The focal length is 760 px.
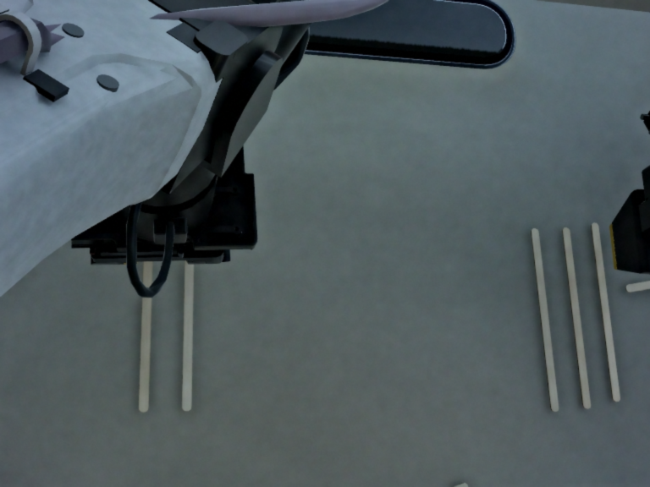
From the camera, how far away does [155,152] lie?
0.214 m

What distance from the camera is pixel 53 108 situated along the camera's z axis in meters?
0.167

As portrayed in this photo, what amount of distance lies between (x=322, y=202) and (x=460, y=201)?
0.362ft

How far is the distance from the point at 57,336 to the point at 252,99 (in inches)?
12.25

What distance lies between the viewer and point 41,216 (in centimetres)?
17.1

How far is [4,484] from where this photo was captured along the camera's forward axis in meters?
0.474

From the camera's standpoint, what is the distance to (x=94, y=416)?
49.5 centimetres

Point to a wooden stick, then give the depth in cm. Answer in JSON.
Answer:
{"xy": [582, 384], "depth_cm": 57.0}

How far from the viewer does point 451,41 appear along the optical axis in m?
0.627

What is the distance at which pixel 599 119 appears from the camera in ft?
2.098

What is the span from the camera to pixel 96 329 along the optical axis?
1.673ft

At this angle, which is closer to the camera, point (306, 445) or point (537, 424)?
point (306, 445)

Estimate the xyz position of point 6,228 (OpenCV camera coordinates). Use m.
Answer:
(-0.065, -0.003, 0.156)

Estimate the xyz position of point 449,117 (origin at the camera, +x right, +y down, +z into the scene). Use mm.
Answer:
(100, -101, 610)

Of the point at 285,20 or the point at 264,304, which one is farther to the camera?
the point at 264,304

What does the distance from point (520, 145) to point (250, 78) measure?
16.16 inches

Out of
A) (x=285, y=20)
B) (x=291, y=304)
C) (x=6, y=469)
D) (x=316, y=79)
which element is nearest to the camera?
(x=285, y=20)

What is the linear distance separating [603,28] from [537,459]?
374 millimetres
